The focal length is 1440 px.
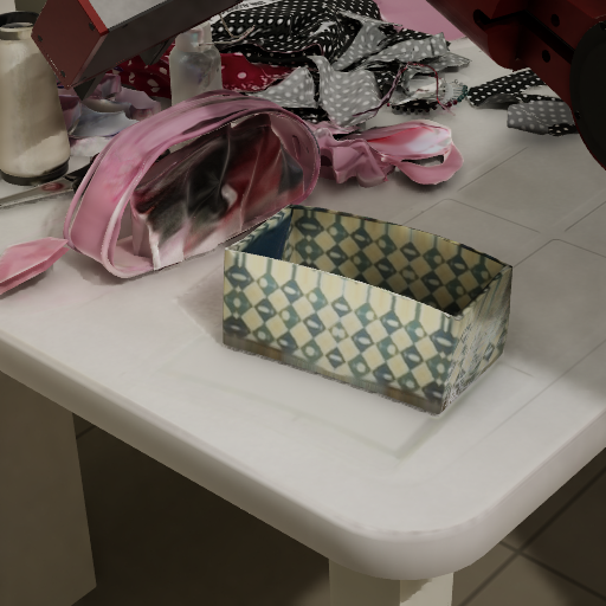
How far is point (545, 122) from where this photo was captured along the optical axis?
1.08 metres

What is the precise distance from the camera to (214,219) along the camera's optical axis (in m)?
0.93

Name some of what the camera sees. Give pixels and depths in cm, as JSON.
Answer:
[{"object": "grey polka dot scrap", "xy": [362, 84], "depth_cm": 109.2}, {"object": "polka dot fabric strip", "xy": [530, 118], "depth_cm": 107.1}, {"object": "pink trimmed clear pouch", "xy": [175, 179], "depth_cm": 89.5}, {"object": "pink fabric scrap", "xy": [348, 159], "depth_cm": 100.8}, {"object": "black polka dot strip", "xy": [479, 96], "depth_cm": 113.6}]

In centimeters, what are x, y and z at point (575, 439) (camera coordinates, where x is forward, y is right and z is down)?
(77.5, 14.7, 7.4)

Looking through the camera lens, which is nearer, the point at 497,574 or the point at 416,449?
the point at 416,449

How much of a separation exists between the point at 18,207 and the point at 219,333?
8.63 inches

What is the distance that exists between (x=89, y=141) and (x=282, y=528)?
41.1 cm

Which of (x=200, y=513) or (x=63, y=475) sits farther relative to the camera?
(x=200, y=513)

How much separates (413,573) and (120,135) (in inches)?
13.83

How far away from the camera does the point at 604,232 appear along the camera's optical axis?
959 mm

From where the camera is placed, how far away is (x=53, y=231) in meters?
0.97

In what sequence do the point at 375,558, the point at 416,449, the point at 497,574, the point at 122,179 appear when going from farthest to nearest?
the point at 497,574 → the point at 122,179 → the point at 416,449 → the point at 375,558

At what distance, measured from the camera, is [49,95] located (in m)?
1.00

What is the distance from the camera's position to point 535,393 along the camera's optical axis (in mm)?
806

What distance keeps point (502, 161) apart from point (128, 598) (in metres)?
0.85

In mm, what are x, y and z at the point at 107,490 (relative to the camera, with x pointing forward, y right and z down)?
(1839, -251, 240)

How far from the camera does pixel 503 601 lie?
1.66 meters

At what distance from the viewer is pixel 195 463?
0.78m
